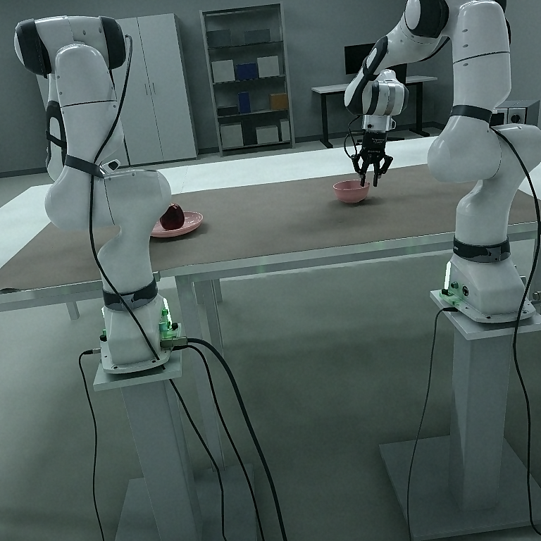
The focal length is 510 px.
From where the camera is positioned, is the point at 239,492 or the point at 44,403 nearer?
the point at 239,492

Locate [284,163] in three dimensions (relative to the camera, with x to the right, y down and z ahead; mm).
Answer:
(64, -500, 2387)

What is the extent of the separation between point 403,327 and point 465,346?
1155mm

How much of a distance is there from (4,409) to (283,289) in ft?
4.847

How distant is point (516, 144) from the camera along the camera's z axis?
3.460 ft

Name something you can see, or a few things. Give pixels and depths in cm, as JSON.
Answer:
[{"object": "pink bowl", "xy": [349, 190], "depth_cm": 162.6}]

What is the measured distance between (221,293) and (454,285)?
1774mm

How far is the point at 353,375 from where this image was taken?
2.065m

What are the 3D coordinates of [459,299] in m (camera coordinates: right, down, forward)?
(0.440, 0.068, 1.186)

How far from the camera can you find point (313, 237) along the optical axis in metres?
1.412

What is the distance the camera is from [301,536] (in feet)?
4.611

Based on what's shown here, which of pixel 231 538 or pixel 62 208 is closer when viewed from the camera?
pixel 62 208

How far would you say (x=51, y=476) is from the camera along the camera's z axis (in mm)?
1717

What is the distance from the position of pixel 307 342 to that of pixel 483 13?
1.588 metres

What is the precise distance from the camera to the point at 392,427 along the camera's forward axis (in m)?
1.760

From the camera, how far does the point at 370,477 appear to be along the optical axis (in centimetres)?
157.1

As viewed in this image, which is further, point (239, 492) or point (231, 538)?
point (239, 492)

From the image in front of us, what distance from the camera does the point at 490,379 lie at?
4.027 ft
